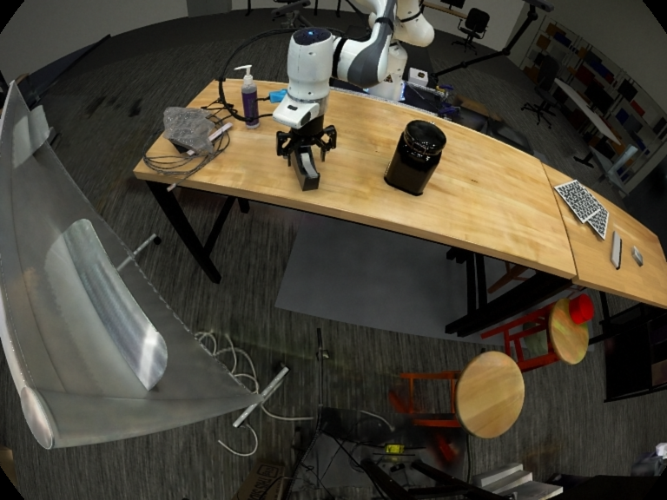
> Is distance camera to the calibration board at (584, 202) smaller than 200 cm?
Yes.
> Find the depth of the light bar-shaped block at (618, 245).
77.6 cm.
> Less than 90 cm between the lens and the crumpled plastic bag at (188, 131)?
Yes.
> In terms of depth, which comes first from the camera: the black square jar at (412, 178) or the surface at (497, 360)?
The black square jar at (412, 178).
> I'm checking: the red cylinder at (581, 303) further than 200 cm from the camera?
No.
> how far is the crumpled plastic bag at (188, 131) from the red cylinder at (581, 303) in real life
172.7 cm.
